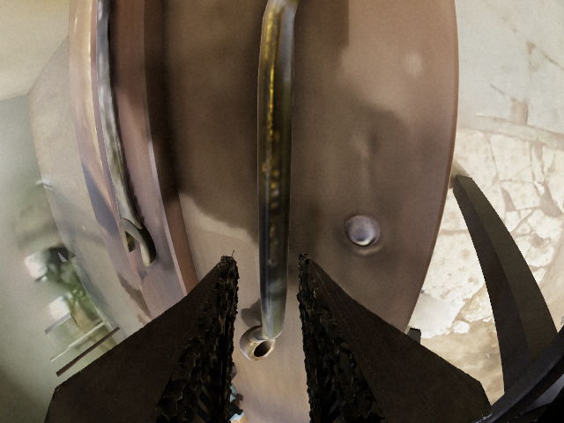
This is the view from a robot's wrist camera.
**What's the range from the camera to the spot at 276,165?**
About 9.5 cm

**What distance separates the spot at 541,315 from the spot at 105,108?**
About 36.7 cm

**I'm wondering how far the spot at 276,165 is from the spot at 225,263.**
About 4.0 cm

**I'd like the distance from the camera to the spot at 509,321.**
About 15.5 cm

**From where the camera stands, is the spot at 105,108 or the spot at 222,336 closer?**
The spot at 222,336

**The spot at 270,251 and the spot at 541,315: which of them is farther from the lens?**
The spot at 541,315

